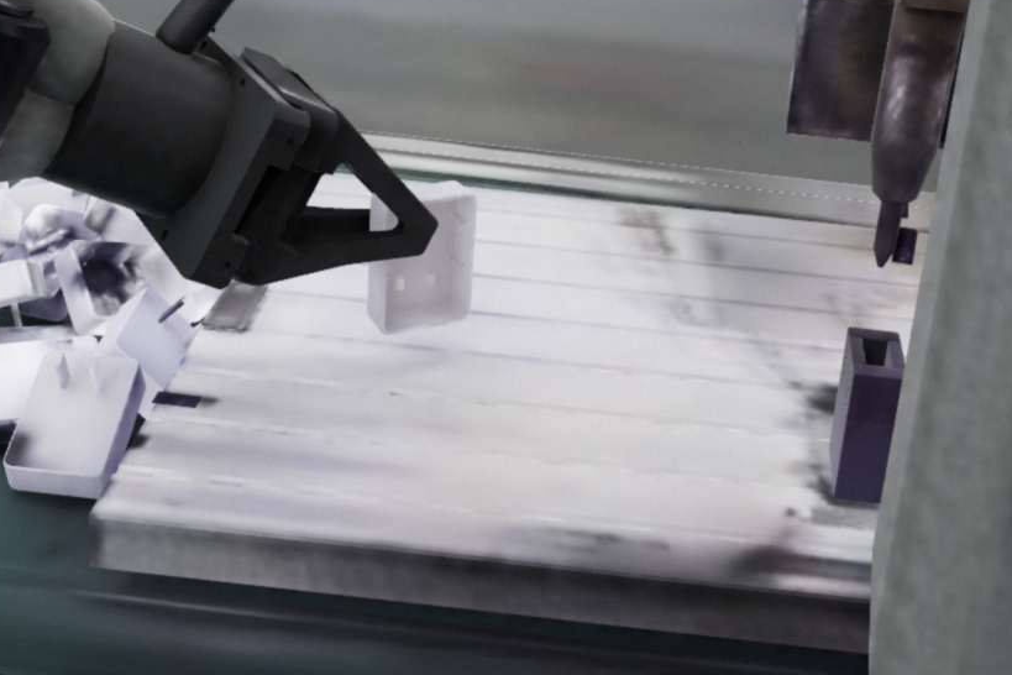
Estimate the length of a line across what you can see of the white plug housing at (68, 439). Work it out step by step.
True size ≈ 5.2 cm
Edge pixels: (51, 494), (97, 354)
Size in pixels = √((97 - 51)² + (494 - 354)²) = 147 px
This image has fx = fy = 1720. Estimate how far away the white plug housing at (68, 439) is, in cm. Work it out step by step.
Distance = focal length · true size / size in pixels = 1720 · 5.2 / 147 = 60.8 cm
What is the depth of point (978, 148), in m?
0.362
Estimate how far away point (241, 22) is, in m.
1.176
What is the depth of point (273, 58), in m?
0.612
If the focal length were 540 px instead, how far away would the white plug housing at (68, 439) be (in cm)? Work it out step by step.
Distance = focal length · true size / size in pixels = 540 · 5.2 / 147 = 19.1 cm
